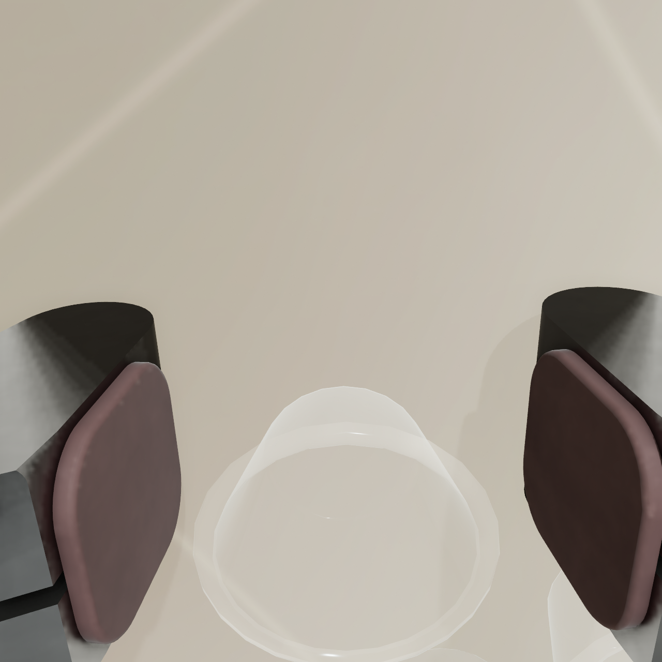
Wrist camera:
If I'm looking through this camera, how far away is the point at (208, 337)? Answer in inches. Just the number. 4.8
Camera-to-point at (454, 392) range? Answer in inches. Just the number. 4.9
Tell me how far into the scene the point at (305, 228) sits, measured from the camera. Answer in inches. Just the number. 4.5
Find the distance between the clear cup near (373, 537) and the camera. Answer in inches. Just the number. 5.1
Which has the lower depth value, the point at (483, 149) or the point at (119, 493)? point at (119, 493)
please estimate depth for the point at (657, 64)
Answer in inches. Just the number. 4.1
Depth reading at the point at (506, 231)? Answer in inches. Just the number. 4.5
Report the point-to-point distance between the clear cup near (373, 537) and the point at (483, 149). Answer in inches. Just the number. 2.8
